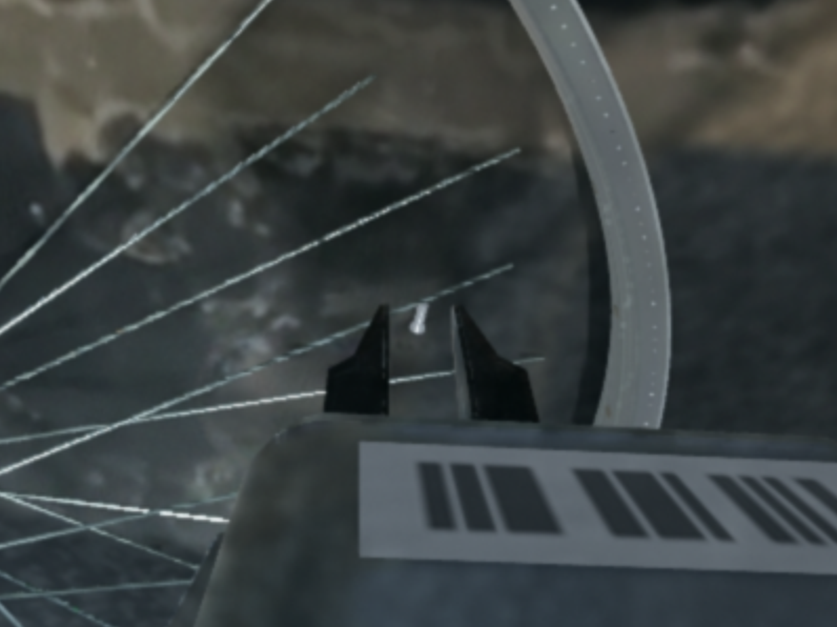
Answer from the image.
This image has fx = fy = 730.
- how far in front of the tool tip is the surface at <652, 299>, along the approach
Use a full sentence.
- Measured along the approach axis, the fingertips are short of the surface at <652, 299> by 2.2 cm.
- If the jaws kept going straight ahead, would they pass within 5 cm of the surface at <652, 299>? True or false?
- false
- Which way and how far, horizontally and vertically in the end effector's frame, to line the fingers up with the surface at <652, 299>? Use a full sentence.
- The sideways and vertical offset from the gripper's axis to the surface at <652, 299> is 6.7 cm right and 1.2 cm down.
